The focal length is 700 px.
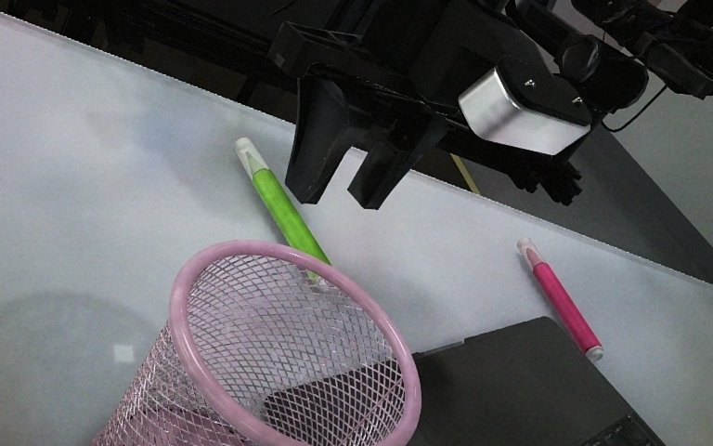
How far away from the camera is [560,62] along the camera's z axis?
868 mm

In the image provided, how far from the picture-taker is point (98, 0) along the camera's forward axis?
66.2 centimetres

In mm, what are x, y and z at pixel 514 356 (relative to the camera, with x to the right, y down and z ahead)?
(103, 87, 456)

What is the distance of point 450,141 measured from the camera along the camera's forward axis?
92.7cm

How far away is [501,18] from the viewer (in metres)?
0.339

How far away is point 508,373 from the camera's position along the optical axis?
437 mm

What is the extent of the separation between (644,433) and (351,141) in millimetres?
295

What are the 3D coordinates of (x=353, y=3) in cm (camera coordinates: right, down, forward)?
(-0.4, -24.0, 76.3)

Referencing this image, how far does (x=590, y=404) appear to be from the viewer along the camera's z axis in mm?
464

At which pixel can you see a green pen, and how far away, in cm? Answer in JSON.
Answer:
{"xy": [278, 206], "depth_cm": 43.5}

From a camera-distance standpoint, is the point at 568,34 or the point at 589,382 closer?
the point at 589,382

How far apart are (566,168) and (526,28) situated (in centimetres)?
23.0

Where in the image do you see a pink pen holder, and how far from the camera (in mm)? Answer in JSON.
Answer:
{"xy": [167, 417], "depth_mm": 284}

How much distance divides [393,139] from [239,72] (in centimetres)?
38.7

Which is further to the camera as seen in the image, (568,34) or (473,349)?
(568,34)

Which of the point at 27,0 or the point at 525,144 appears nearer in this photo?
the point at 525,144

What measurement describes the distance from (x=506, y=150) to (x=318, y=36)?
623mm

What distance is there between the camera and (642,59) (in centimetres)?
78.8

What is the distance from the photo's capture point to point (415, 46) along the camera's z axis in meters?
0.345
